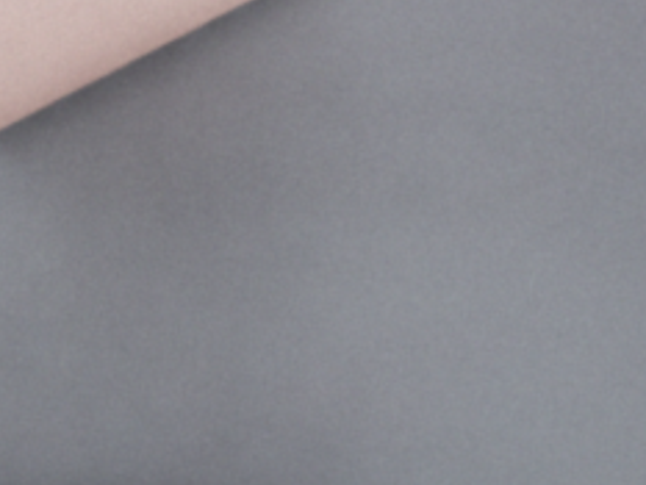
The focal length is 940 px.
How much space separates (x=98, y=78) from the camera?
151 millimetres

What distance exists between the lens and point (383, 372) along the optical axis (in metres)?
0.128

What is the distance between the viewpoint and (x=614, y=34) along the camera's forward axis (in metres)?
0.149

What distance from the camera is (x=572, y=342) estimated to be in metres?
0.129

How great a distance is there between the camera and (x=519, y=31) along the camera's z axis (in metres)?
0.150

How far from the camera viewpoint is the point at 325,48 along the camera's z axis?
15.1 centimetres

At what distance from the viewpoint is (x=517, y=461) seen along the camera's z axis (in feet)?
0.402

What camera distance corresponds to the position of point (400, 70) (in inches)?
5.83

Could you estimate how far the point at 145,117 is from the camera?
14.7cm
